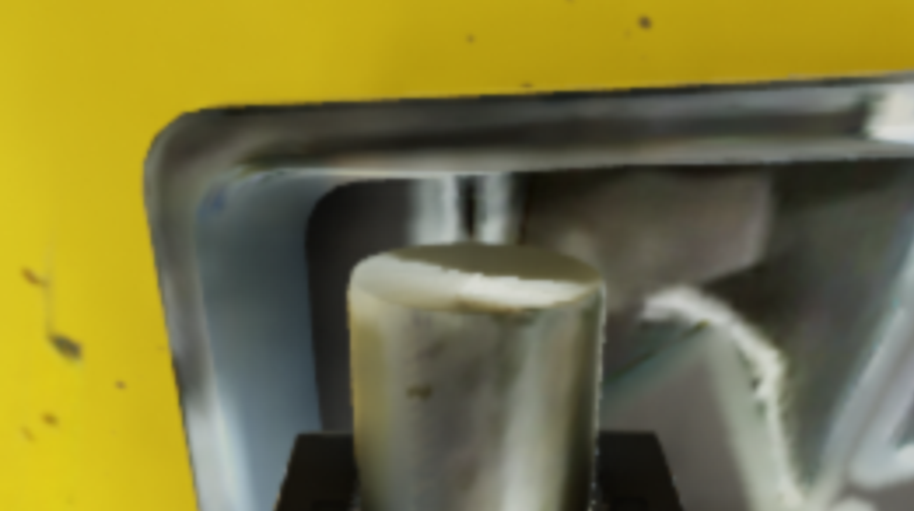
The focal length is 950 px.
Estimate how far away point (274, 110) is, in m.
0.117
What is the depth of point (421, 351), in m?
0.098
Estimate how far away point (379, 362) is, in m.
0.102
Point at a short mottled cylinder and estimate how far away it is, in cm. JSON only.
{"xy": [435, 449], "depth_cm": 10.2}
